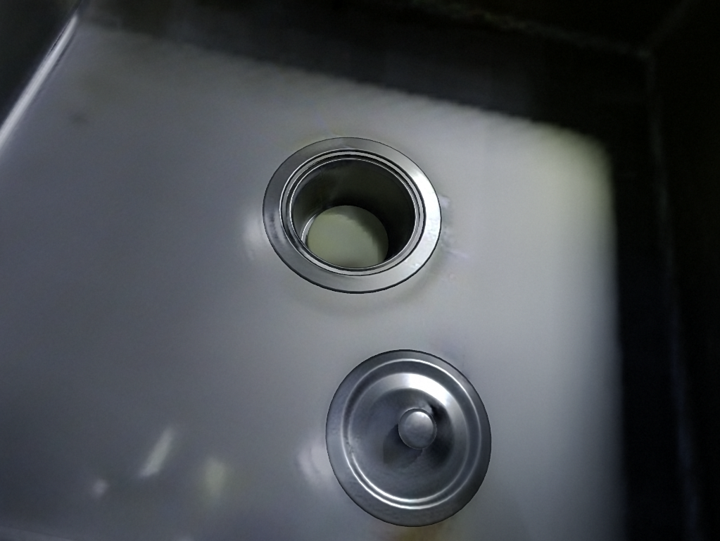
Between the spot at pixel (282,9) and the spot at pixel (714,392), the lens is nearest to the spot at pixel (714,392).
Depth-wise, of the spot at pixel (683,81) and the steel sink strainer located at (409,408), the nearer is the steel sink strainer located at (409,408).
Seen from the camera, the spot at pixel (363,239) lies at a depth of 304 millimetres.
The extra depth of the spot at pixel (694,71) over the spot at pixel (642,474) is 65 millimetres.
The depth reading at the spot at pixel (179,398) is 219 millimetres.
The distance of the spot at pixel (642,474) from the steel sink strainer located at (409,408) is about 117 millimetres.
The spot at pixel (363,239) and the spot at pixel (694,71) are 227 millimetres apart.
